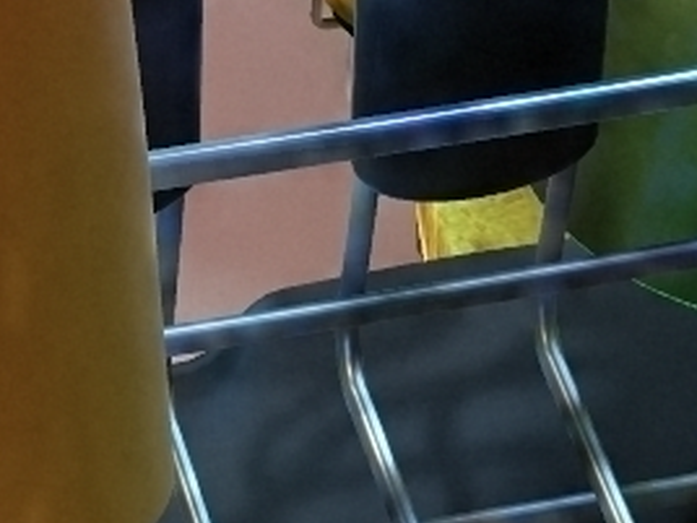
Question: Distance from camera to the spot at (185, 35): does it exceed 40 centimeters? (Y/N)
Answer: Y

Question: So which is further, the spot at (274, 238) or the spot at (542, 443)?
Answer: The spot at (274, 238)

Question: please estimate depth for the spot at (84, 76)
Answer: 43.9 centimeters

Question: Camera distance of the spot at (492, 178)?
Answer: 65.2 centimeters

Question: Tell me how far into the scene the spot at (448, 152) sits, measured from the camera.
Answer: 64.6 centimeters

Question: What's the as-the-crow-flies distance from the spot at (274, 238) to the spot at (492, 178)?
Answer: 41.0 centimeters

